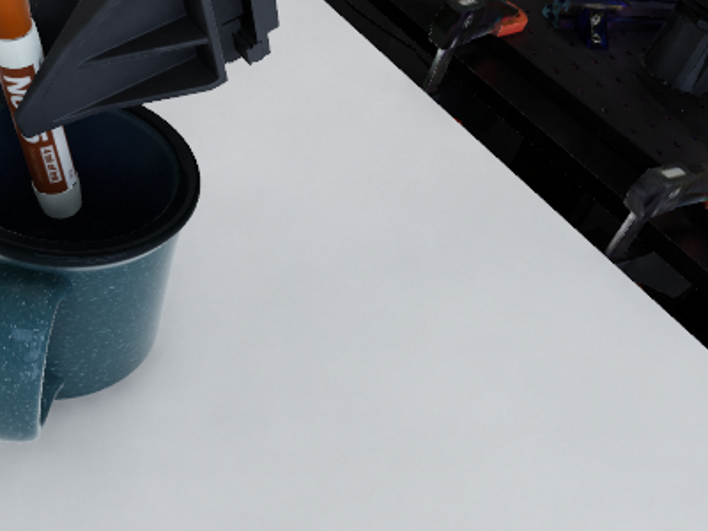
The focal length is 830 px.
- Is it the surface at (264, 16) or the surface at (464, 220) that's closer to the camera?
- The surface at (264, 16).
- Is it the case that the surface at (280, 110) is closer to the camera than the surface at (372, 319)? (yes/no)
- No.
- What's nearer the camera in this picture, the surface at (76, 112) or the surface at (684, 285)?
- The surface at (76, 112).
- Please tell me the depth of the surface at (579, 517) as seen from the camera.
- Approx. 39.5 centimeters.
